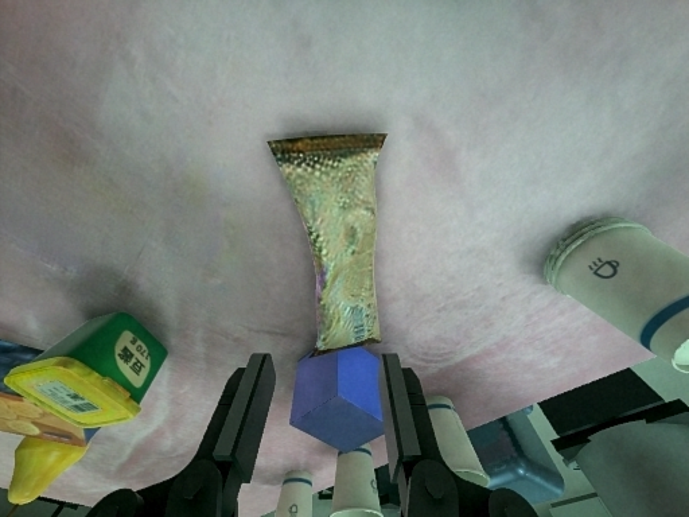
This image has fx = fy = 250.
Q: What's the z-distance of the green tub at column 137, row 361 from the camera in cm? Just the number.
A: 25.0
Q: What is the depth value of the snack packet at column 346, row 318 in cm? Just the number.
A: 20.8
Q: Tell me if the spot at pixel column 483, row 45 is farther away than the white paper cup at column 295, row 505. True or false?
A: False
